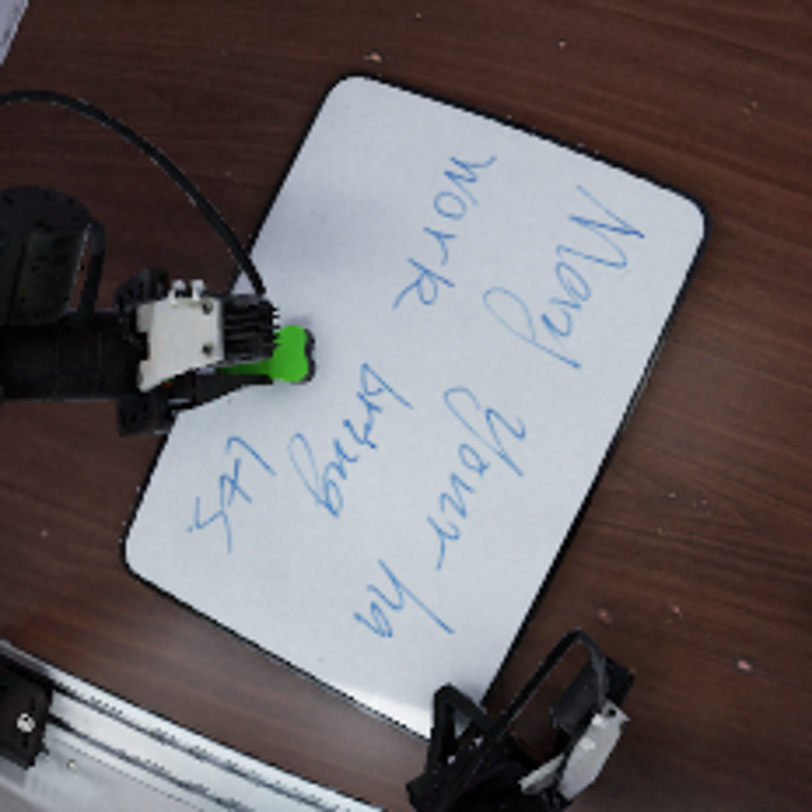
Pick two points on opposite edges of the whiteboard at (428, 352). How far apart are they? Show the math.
Physical size ≈ 41.7 cm
Edges: (283, 667), (531, 129)
Apparent size = √((531 - 283)² + (667 - 129)²) = 592 px
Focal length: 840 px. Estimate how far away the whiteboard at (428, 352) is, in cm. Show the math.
Distance from the camera = focal length × physical size / apparent size = 840 × 41.7 / 592 = 59.2 cm
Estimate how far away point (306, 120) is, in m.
0.579
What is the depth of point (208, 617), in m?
0.599
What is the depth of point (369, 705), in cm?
57.4
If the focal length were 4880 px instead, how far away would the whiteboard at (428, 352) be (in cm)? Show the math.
Distance from the camera = focal length × physical size / apparent size = 4880 × 41.7 / 592 = 343.7 cm
